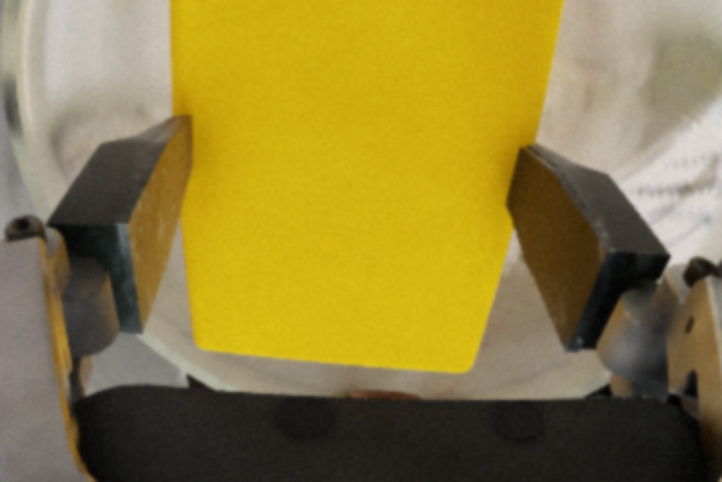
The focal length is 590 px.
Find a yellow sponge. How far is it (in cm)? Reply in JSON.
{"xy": [390, 238], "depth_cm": 12.9}
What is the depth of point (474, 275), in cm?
13.2
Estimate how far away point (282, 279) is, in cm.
13.9
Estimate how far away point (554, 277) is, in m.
0.094
